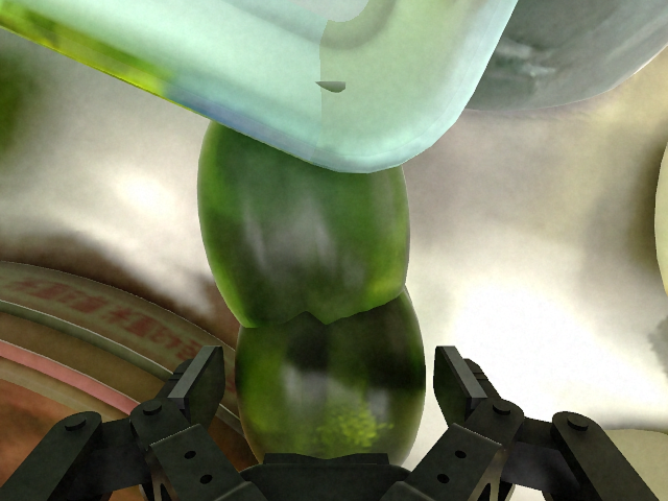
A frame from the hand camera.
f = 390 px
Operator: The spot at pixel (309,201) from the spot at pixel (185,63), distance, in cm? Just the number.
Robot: 5.0
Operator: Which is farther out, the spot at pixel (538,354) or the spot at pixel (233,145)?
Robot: spot at pixel (538,354)
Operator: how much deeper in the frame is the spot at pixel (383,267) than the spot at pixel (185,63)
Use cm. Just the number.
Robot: 3.0
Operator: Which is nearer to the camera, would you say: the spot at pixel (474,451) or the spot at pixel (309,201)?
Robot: spot at pixel (474,451)
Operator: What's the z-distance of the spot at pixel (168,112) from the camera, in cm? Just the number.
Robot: 19.2
